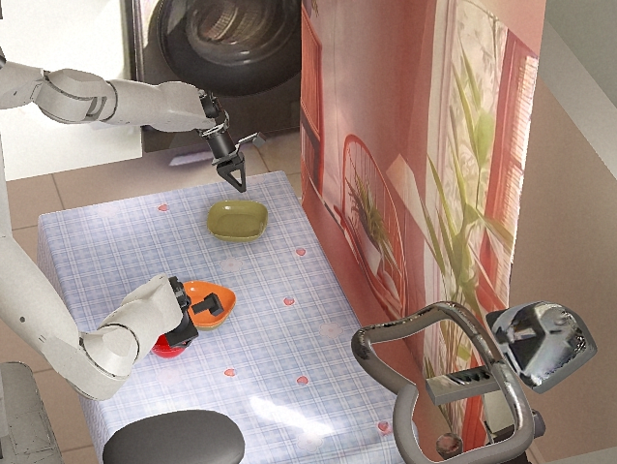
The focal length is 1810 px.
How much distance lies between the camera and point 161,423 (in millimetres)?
3299

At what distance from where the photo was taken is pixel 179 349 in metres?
3.969

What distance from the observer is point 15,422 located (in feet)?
13.626

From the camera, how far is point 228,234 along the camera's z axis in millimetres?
4353

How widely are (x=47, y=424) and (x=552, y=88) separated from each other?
1.372 metres

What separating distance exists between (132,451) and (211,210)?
1.232 metres

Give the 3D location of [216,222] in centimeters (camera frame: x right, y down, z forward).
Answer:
(-22.4, -2.3, 439.0)

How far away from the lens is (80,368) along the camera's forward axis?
3.284 meters

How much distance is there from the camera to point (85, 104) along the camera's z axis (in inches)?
157.84

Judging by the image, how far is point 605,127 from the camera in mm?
3852

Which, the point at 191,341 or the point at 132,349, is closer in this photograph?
the point at 132,349

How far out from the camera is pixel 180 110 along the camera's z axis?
4223 mm

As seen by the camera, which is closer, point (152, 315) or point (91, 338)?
point (91, 338)

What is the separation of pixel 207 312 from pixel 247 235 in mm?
299

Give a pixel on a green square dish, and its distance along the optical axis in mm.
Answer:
(246, 219), 4401 mm

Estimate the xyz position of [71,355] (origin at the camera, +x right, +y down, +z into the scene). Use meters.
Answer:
(-0.430, 0.224, 3.282)

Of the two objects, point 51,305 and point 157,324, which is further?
point 157,324

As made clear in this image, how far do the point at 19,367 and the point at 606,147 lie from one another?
1.490 m
